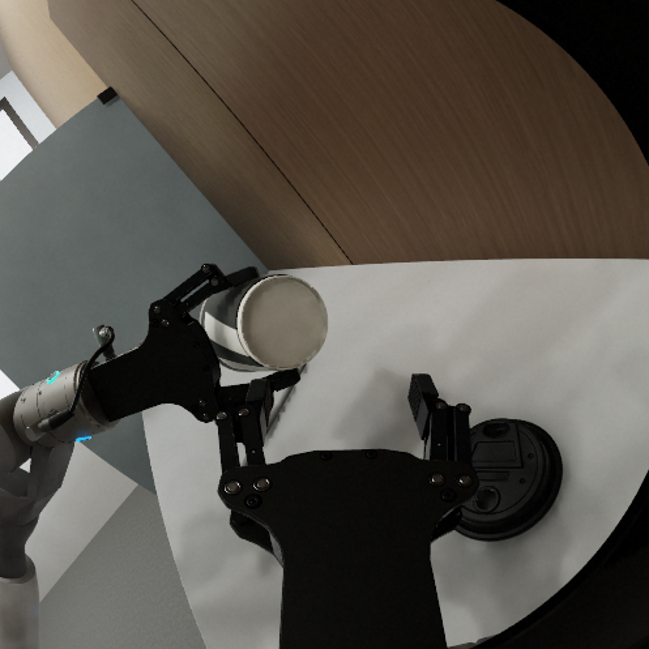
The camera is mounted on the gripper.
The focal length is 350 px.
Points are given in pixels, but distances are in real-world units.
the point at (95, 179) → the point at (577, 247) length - 36.2 inches
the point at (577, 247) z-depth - 10.9 inches
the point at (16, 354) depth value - 23.9 inches
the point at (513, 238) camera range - 13.0 inches
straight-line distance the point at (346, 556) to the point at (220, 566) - 11.3 inches
